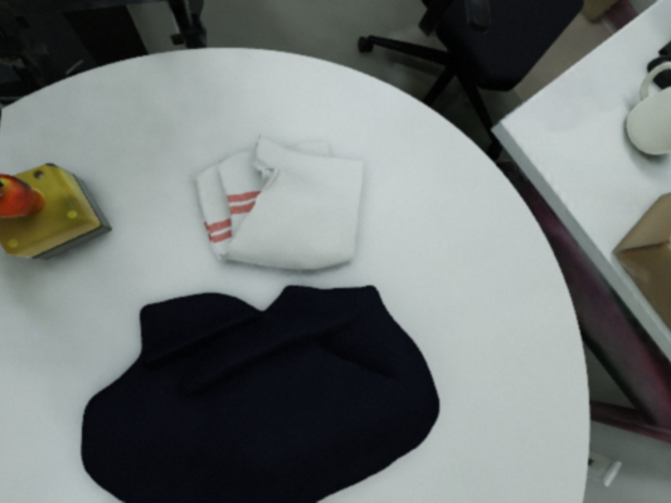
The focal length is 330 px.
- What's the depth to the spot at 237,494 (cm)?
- 31.5 centimetres
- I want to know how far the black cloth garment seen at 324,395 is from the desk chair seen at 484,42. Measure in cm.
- 104.6 centimetres
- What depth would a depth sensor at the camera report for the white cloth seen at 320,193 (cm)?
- 40.2 centimetres
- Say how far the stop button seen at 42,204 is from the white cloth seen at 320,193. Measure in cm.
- 27.9 centimetres
